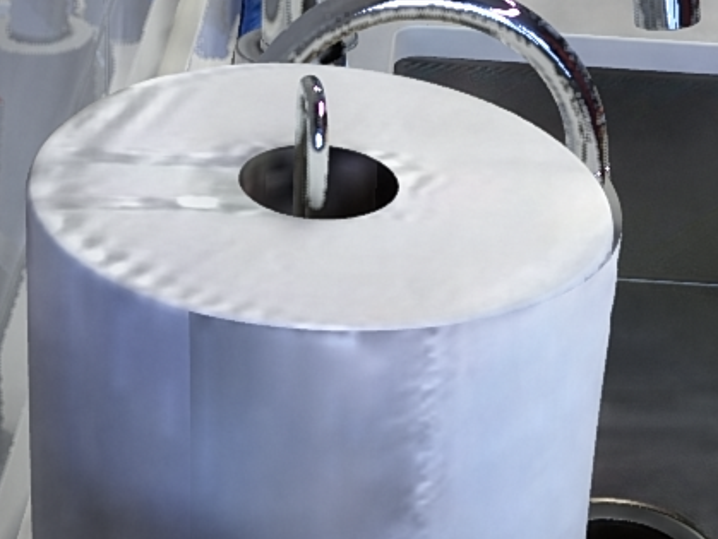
estimated 3D distance, the chrome faucet at (304, 45) to the spot at pixel (484, 313) - 40.7cm
direct distance the spot at pixel (634, 387)–the paper towel stand at (314, 165) - 89.0cm
closest to lens, the chrome faucet at (304, 45) or the paper towel stand at (314, 165) - the paper towel stand
the spot at pixel (670, 305) to the spot at pixel (571, 488) straight line - 93.0cm
nearer item, the spot at pixel (484, 313) vs the spot at pixel (652, 510) - the spot at pixel (484, 313)
more distant: the spot at pixel (634, 387) or the spot at pixel (571, 488) - the spot at pixel (634, 387)
